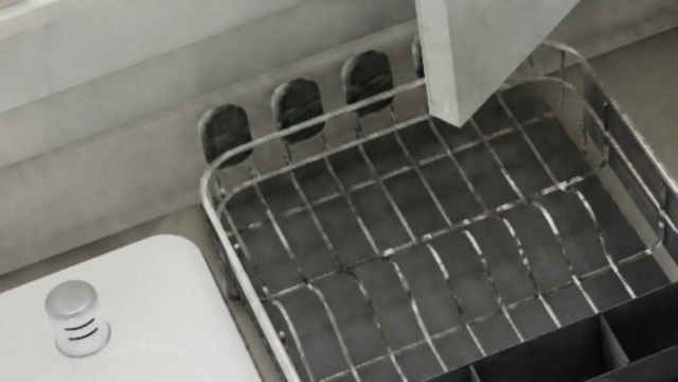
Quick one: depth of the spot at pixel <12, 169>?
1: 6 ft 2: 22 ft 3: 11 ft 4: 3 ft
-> 1: 6 ft
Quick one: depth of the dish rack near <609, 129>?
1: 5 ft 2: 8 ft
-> 1: 5 ft
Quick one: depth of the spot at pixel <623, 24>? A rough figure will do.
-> 6 ft
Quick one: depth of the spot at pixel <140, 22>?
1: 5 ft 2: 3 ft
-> 1: 5 ft
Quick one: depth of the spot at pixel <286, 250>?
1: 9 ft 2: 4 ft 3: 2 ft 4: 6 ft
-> 4: 6 ft
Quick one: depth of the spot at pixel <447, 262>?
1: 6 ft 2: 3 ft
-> 1: 6 ft
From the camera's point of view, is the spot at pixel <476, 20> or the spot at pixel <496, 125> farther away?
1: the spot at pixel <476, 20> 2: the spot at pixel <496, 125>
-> 2: the spot at pixel <496, 125>
